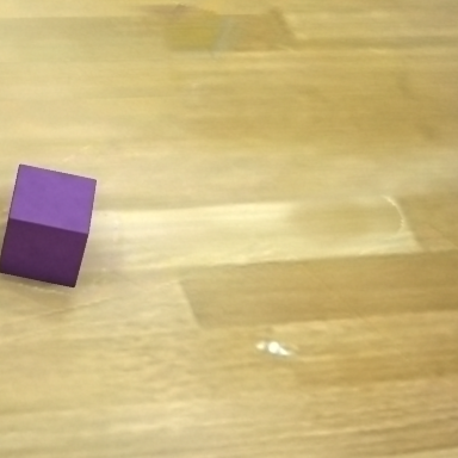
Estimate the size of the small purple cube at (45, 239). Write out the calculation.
Actual span ≈ 3.5 cm
Endpoints: (37, 280), (59, 171)
Apparent span = √((59 − 37)² + (280 − 171)²) = 111 px
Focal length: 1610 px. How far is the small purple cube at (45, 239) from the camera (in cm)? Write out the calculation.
Depth = focal length × actual span ÷ apparent span = 1610 × 3.5 ÷ 111 = 50.8 cm
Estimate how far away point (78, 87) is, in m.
0.592
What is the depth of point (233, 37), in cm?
63.0
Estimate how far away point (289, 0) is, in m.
0.654
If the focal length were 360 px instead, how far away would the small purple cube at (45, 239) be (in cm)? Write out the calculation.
Depth = focal length × actual span ÷ apparent span = 360 × 3.5 ÷ 111 = 11.4 cm
